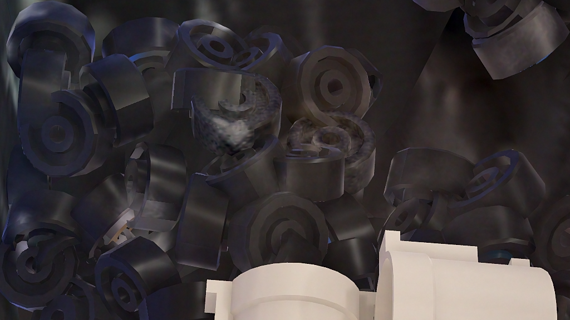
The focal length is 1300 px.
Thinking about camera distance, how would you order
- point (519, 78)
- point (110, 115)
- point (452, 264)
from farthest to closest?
point (519, 78), point (110, 115), point (452, 264)

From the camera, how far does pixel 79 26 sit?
1.405 feet

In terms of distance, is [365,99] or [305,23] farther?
[305,23]

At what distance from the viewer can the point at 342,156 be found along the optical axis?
397 millimetres

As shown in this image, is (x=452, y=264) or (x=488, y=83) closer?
(x=452, y=264)

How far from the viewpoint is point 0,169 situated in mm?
426

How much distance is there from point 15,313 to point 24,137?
0.07 m

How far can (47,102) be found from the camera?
41.4 centimetres

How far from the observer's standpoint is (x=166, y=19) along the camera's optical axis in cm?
43.3

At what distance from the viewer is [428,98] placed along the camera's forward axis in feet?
1.54

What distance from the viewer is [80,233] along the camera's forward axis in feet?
1.38

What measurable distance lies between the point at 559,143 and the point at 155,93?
14.0cm

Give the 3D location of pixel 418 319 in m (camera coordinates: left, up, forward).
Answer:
(-0.033, -0.040, 0.324)

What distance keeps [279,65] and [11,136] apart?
3.81 inches

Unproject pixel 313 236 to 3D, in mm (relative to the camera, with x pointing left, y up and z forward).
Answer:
(-8, -23, 392)

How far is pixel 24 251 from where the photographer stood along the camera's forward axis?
42.5 cm

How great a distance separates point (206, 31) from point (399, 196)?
88mm
